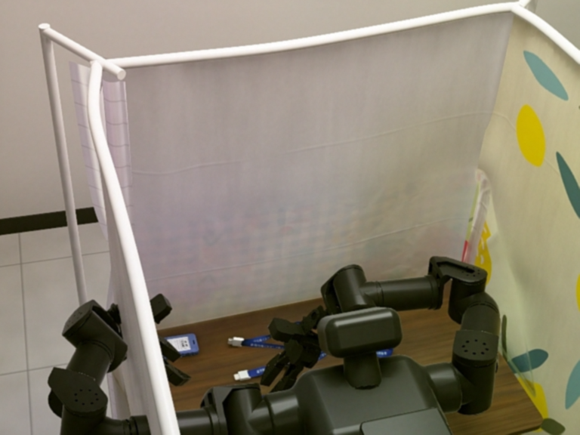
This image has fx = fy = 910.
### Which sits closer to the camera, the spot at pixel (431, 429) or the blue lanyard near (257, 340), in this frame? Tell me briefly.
Going with the spot at pixel (431, 429).

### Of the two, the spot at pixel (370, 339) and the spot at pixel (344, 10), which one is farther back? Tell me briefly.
I think the spot at pixel (344, 10).

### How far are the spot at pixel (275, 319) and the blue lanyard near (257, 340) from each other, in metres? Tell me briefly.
That's roughly 0.44 metres.

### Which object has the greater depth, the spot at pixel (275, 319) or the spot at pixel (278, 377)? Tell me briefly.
It's the spot at pixel (278, 377).

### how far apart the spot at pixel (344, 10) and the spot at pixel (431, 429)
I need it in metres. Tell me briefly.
2.47 metres

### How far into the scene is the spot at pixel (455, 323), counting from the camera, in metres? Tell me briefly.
Depth: 2.59 metres.

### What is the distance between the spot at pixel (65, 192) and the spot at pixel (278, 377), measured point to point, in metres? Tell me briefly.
~0.73 metres

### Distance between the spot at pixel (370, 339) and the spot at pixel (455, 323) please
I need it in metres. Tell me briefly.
I get 0.94 metres.

